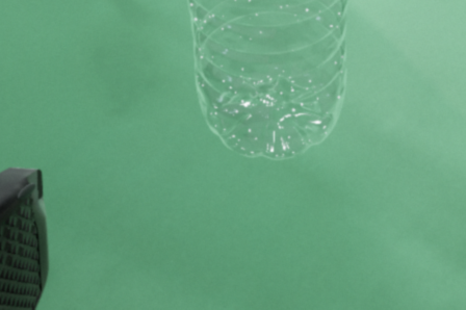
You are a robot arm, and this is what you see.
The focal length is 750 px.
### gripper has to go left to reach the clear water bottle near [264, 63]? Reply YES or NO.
YES

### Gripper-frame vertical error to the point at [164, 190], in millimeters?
down by 85 mm

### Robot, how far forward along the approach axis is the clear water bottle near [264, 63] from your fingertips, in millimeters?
140 mm

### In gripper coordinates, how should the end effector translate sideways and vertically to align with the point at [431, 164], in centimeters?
right by 3.5 cm, then down by 8.2 cm

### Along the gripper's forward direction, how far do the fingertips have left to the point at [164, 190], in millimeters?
147 mm

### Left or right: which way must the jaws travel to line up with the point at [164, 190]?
left

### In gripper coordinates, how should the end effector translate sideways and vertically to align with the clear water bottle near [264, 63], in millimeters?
left by 28 mm, then down by 28 mm

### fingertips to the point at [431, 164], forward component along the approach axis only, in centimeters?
16.6 cm

